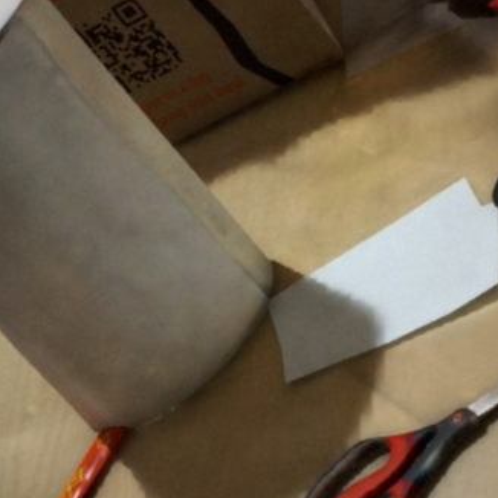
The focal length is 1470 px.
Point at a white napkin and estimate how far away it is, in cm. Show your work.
Pixel: (327, 301)
Opposite edges: (282, 354), (497, 220)
Apparent size = √((497 - 282)² + (354 - 220)²) = 253 px
True size ≈ 16.9 cm
Distance from the camera = focal length · true size / apparent size = 1470 · 16.9 / 253 = 98.2 cm
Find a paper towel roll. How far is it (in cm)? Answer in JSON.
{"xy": [3, 206], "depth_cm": 89.2}
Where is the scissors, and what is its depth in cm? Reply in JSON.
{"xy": [408, 468], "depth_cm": 86.0}
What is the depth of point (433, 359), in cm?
91.5
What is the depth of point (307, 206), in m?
1.092
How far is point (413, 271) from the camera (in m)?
0.977
